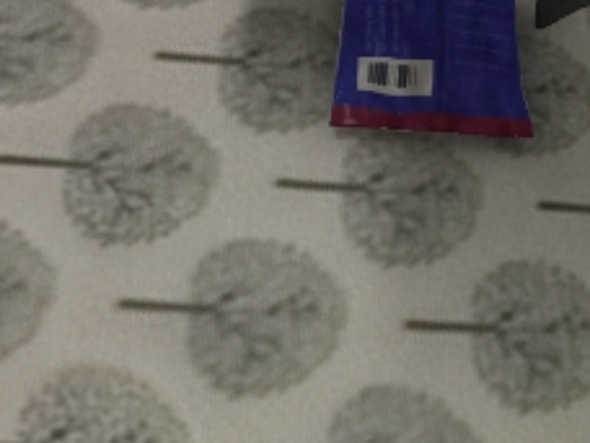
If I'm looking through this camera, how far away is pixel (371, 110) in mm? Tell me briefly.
The picture puts pixel (371, 110) at a depth of 348 mm.

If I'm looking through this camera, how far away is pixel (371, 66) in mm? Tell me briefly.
The picture puts pixel (371, 66) at a depth of 348 mm.

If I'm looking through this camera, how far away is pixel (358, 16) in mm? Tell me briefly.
The picture puts pixel (358, 16) at a depth of 355 mm.

